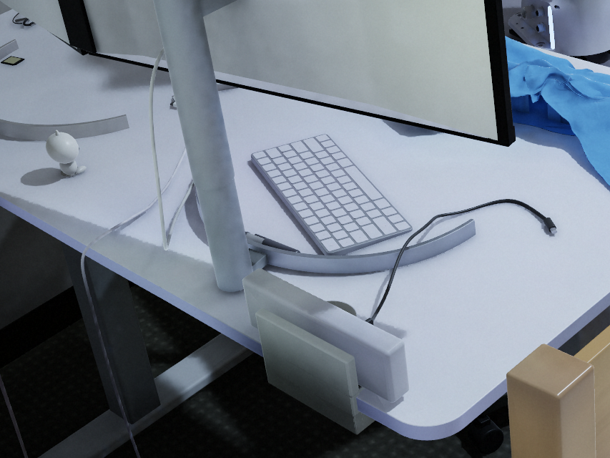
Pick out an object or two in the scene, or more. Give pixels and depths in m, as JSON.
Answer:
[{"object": "white figurine", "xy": [69, 148], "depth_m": 1.764}, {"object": "white keyboard", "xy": [319, 206], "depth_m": 1.629}, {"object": "black cable", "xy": [547, 221], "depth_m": 1.533}]

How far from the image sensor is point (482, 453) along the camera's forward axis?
8.325 feet

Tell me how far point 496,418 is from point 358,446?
28.5 cm

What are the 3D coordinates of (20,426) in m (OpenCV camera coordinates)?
(-0.616, 0.428, 2.812)

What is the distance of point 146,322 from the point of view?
306.8 centimetres

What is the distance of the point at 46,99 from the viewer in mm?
2015

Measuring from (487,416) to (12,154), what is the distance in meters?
1.125

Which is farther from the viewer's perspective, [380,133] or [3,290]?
[3,290]

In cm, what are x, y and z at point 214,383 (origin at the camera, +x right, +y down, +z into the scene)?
(-19.7, 33.9, 284.3)

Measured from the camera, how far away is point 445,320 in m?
1.418

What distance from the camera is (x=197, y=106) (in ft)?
4.528

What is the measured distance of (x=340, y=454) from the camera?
8.545 feet

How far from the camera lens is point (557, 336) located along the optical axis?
1.372 meters

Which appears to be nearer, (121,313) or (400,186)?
(400,186)

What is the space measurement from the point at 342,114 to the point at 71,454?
3.796ft

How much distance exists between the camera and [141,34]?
1.530 m

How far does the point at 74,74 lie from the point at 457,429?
1039 millimetres

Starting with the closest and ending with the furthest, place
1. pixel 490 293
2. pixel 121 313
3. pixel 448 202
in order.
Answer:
pixel 490 293, pixel 448 202, pixel 121 313
